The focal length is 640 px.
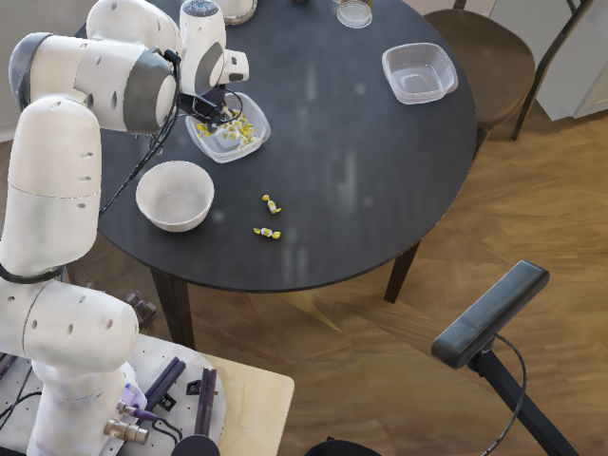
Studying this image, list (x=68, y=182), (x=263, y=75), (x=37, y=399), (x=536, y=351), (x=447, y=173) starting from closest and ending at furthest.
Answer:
(x=68, y=182) < (x=37, y=399) < (x=447, y=173) < (x=263, y=75) < (x=536, y=351)

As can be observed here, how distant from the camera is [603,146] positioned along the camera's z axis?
256.2 centimetres

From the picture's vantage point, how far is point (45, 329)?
82.1cm

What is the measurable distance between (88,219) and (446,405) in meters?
1.49

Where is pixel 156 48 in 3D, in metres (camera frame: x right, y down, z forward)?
(-0.196, -0.237, 0.853)

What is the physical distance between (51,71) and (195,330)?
4.456 ft

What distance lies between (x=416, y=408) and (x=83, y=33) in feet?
4.72

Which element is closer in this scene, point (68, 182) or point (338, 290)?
point (68, 182)

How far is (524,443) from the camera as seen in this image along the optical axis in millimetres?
1953

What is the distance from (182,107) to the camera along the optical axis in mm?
1316

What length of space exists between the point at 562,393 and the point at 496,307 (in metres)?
1.51

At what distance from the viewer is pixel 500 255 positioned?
2.28 metres

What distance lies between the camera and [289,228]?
141.2cm

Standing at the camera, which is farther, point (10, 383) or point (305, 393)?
point (305, 393)

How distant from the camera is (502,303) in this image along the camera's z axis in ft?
2.38

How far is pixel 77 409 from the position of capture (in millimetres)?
1036

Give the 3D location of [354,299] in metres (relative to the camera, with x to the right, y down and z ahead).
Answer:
(0.170, 0.240, 2.151)

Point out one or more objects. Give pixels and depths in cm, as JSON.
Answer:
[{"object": "empty clear plastic container", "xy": [416, 83], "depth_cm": 165.6}, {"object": "white bowl", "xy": [178, 208], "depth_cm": 140.9}]
